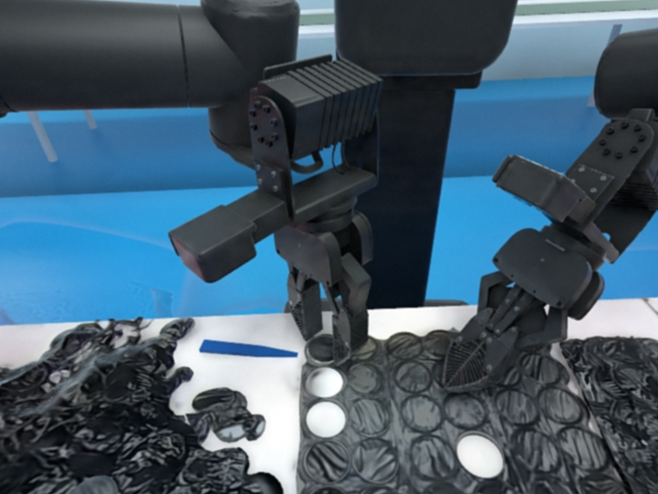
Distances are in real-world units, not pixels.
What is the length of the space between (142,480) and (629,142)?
1.540 ft

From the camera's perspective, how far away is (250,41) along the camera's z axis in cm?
29.9

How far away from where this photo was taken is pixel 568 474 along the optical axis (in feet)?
1.120

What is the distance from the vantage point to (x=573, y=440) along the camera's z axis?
1.197ft

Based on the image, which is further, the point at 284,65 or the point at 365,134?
the point at 365,134

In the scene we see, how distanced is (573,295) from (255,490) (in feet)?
1.001

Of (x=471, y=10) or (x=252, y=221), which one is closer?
(x=252, y=221)

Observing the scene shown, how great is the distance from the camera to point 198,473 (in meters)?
0.347

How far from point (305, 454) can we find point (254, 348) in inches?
5.40

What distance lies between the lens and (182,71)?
0.982ft

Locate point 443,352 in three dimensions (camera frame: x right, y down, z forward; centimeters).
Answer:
(12.4, 11.6, 44.8)

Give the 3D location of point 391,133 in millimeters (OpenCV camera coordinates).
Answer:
(93, -171, 623)

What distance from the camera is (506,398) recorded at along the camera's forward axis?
1.314 feet

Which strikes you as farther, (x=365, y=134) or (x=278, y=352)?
(x=278, y=352)

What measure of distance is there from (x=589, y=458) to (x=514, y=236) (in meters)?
0.199

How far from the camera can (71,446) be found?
0.355 m

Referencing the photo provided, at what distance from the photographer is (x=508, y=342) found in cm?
36.7
